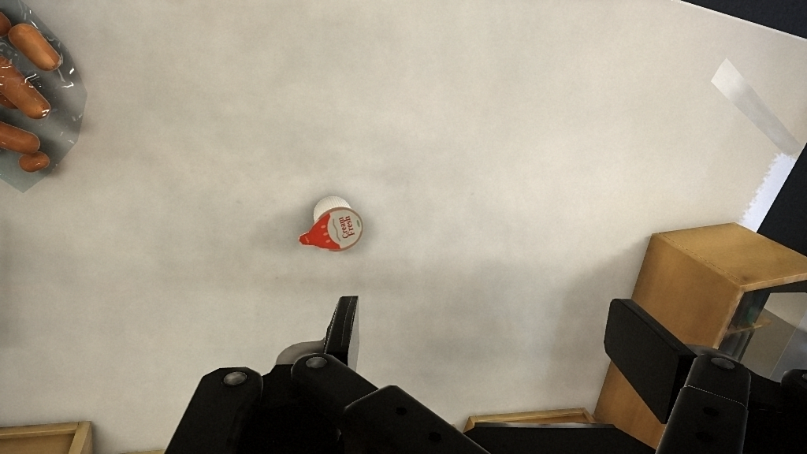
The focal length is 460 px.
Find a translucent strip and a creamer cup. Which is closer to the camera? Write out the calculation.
Translucent strip: at (752, 100), depth ≈ 41.8 cm
Creamer cup: at (332, 234), depth ≈ 31.8 cm
Comparison: 31.8 < 41.8
Closer to the camera: creamer cup
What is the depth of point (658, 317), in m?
0.464
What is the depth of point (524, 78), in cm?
34.2
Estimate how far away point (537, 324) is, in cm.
47.0
